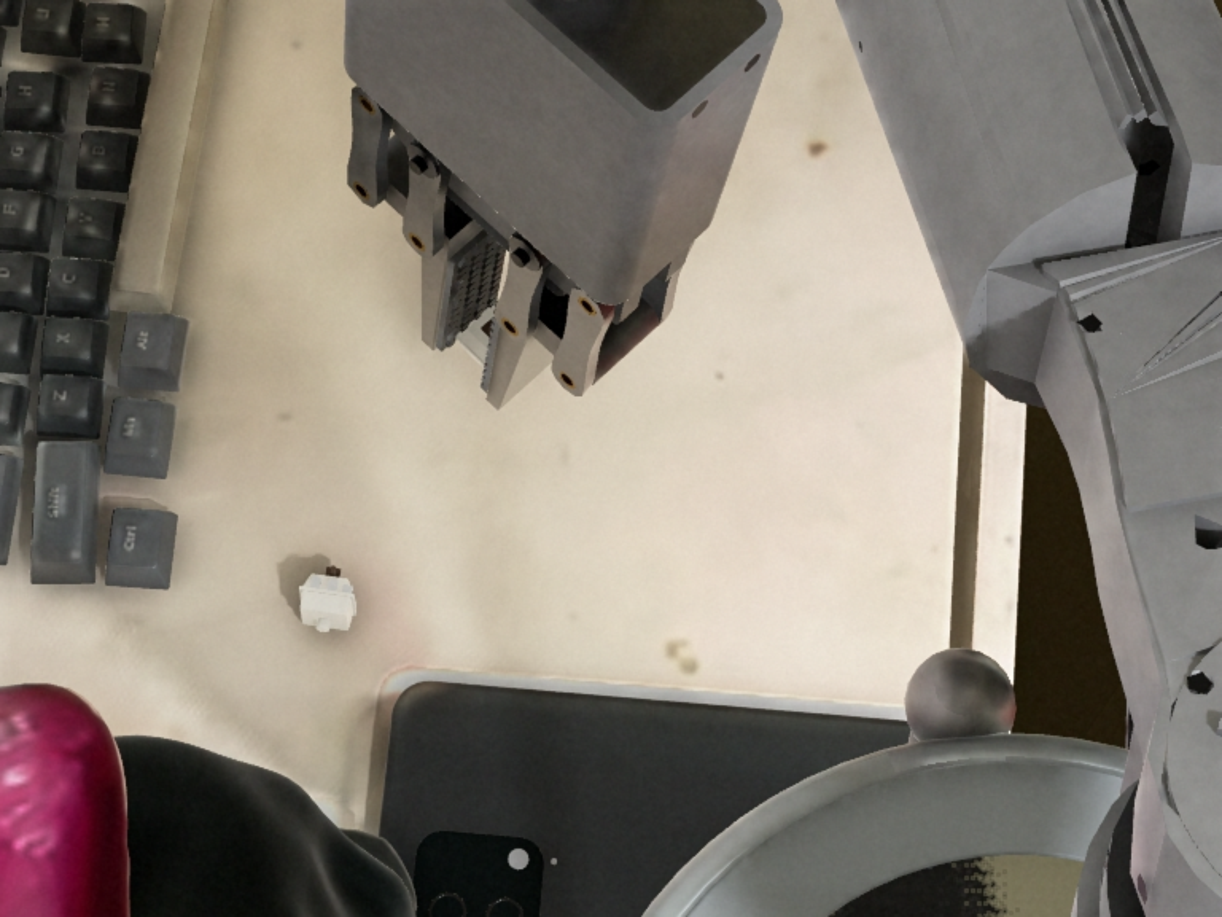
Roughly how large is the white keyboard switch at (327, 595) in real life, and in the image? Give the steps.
True size ≈ 1.5 cm
Endpoints: (325, 574), (330, 628)
Size in pixels = √((330 − 325)² + (628 − 574)²) = 54 px
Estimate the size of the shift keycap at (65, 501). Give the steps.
True size ≈ 4.0 cm
Endpoints: (62, 583), (68, 441)
Size in pixels = √((68 − 62)² + (583 − 441)²) = 142 px
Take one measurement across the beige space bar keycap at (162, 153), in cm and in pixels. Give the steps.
True size ≈ 1.8 cm
Endpoints: (137, 149), (198, 160)
Size in pixels = √((198 − 137)² + (160 − 149)²) = 62 px
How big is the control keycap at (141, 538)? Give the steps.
True size ≈ 2.2 cm
Endpoints: (136, 587), (145, 509)
Size in pixels = √((145 − 136)² + (587 − 509)²) = 79 px
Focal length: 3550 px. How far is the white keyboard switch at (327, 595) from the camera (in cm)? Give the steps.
Distance = focal length × true size ÷ size in pixels = 3550 × 1.5 ÷ 54 = 98.6 cm
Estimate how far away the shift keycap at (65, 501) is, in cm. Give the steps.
Distance = focal length × true size ÷ size in pixels = 3550 × 4.0 ÷ 142 = 100.0 cm
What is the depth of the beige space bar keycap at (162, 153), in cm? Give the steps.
Distance = focal length × true size ÷ size in pixels = 3550 × 1.8 ÷ 62 = 103.1 cm
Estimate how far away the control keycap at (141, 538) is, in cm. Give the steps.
Distance = focal length × true size ÷ size in pixels = 3550 × 2.2 ÷ 79 = 98.9 cm
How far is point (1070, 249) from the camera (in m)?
0.536
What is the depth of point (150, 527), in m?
0.983
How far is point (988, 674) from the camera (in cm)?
68.9
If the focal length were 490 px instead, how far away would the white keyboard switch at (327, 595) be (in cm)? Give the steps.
Distance = focal length × true size ÷ size in pixels = 490 × 1.5 ÷ 54 = 13.6 cm
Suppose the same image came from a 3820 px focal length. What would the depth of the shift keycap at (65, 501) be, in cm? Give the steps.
Distance = focal length × true size ÷ size in pixels = 3820 × 4.0 ÷ 142 = 107.6 cm
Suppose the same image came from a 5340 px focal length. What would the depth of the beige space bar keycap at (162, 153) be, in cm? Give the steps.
Distance = focal length × true size ÷ size in pixels = 5340 × 1.8 ÷ 62 = 155.0 cm
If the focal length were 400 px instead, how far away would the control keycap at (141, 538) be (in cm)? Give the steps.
Distance = focal length × true size ÷ size in pixels = 400 × 2.2 ÷ 79 = 11.1 cm
